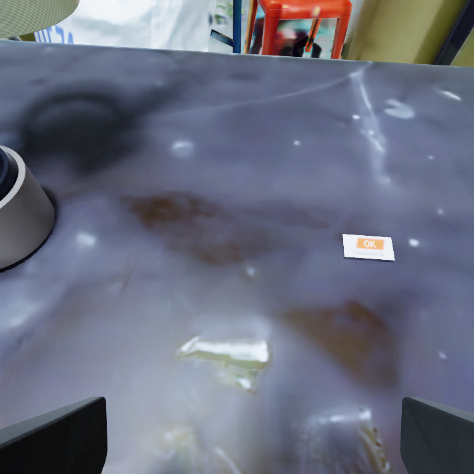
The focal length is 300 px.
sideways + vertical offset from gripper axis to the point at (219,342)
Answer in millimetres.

Left: 15 mm, down: 37 mm.

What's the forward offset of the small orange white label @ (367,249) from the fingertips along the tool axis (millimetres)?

170 mm.

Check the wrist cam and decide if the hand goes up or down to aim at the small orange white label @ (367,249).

Up.

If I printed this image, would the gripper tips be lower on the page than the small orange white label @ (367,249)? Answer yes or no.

Yes.

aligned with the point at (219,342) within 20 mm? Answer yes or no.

No.

